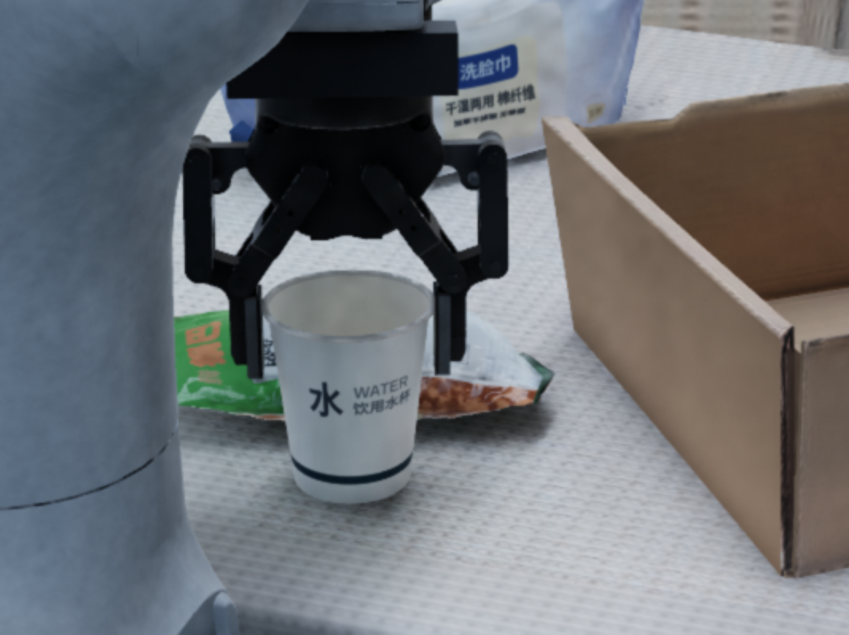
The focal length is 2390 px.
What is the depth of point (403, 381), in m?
1.03
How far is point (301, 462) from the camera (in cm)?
104.8
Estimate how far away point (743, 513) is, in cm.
102.3
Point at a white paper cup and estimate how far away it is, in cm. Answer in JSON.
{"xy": [349, 385], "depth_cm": 101.7}
